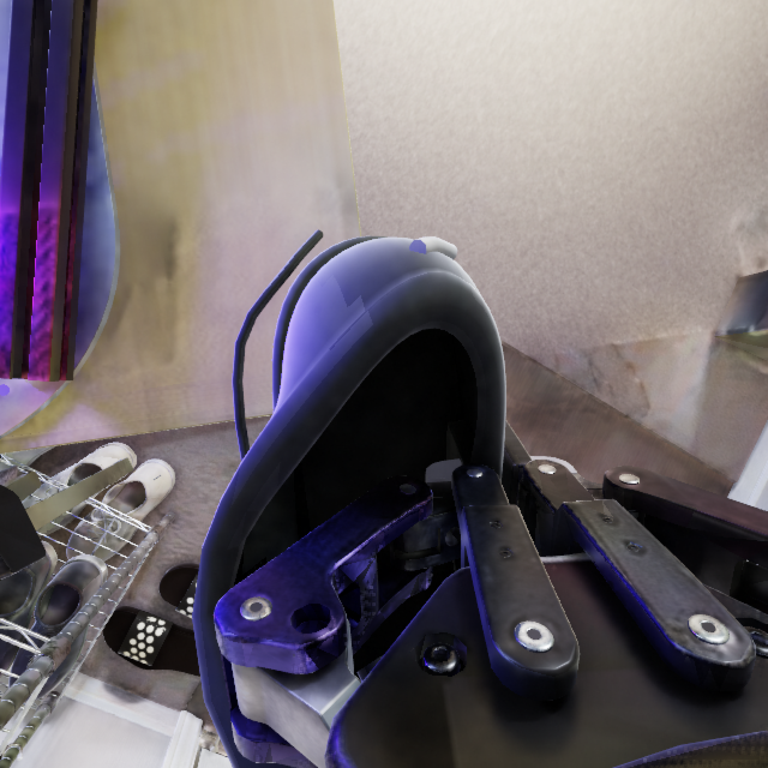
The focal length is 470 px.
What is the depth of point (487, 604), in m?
0.07
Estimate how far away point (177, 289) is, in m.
0.25
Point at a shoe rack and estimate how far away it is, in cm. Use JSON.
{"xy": [60, 651], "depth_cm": 56.1}
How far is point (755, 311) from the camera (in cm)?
130.9
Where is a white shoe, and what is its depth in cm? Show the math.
Position in the image: (138, 496)
Opposite edges: (129, 477), (157, 505)
Size in pixels = √((157 - 129)² + (505 - 477)²) = 40 px
Physical size ≈ 9.2 cm
Depth = focal length · physical size / size in pixels = 470 · 9.2 / 40 = 108.1 cm
